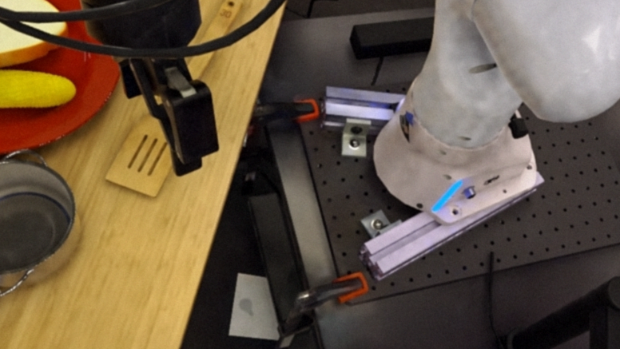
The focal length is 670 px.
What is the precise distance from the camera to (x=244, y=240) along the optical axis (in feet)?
5.37

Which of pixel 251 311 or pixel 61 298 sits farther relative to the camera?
pixel 251 311

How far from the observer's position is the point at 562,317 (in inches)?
27.32

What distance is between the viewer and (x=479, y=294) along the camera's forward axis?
870mm

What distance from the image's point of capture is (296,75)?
983 mm

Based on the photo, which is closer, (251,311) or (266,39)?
(266,39)

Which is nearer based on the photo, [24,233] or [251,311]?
[24,233]

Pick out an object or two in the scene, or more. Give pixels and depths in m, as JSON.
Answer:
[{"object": "wooden slotted spatula", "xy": [137, 184], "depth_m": 0.772}, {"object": "silver pot", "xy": [21, 222], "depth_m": 0.741}]

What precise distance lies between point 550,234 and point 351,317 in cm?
30.6

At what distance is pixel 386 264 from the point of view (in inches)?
31.79

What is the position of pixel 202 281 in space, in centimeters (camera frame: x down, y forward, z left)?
(24.6, 158.3, 24.4)

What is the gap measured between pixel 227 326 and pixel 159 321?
0.85 metres

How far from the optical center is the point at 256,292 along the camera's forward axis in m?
1.58

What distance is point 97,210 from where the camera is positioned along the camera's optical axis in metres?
0.76

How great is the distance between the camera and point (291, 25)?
40.21 inches

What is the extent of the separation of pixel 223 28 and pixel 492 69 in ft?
1.22

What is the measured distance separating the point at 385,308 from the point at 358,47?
1.258 ft

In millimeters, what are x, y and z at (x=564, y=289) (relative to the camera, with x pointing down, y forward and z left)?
(157, 889, -346)
